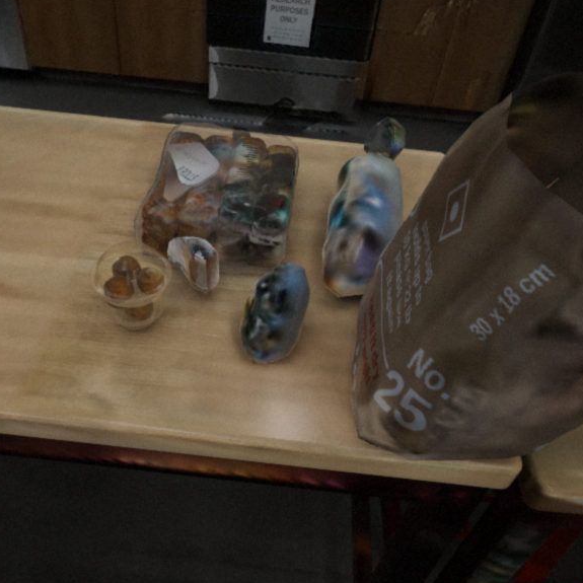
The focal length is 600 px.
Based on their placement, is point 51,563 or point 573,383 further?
point 51,563

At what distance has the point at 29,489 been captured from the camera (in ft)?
4.994

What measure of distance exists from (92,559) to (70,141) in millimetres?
1011

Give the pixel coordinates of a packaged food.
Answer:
(202, 180)

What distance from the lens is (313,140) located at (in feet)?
3.319

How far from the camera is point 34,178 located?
33.91 inches

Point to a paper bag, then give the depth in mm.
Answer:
(504, 351), 432 mm

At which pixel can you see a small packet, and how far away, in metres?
(289, 287), 0.628 metres

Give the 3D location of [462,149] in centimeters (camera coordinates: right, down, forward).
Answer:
(13.0, -10.8, 45.8)

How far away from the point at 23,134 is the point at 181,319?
0.484 m

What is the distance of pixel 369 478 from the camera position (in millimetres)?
662

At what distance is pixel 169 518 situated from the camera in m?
1.510

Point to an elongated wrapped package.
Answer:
[364, 232]

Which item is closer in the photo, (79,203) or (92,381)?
(92,381)

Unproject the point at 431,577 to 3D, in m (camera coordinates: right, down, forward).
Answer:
(0.341, 0.698, 1.482)

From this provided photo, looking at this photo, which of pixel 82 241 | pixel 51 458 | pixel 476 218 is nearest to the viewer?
pixel 476 218

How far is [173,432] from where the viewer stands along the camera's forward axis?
23.33 inches

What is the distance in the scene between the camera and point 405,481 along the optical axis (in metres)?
0.662

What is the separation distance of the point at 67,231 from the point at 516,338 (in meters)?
0.595

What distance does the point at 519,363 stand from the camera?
43.1 cm

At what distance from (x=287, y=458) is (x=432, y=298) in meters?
0.245
